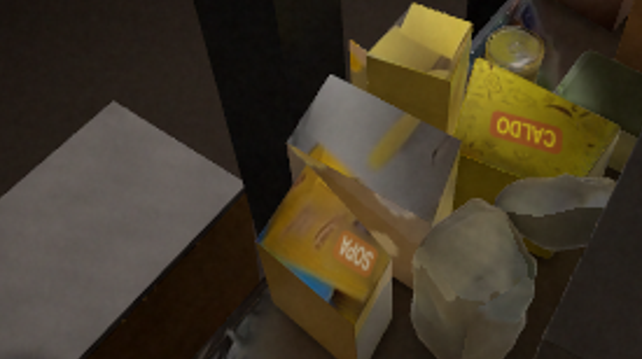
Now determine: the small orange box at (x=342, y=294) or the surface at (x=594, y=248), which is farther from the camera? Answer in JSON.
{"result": "small orange box at (x=342, y=294)"}
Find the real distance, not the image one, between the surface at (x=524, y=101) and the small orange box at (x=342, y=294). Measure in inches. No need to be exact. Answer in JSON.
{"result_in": 11}
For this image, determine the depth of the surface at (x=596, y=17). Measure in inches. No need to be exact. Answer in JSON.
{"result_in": 41}
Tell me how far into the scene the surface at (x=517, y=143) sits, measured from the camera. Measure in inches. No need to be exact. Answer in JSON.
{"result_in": 31}
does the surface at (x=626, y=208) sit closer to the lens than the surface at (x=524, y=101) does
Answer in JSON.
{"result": true}
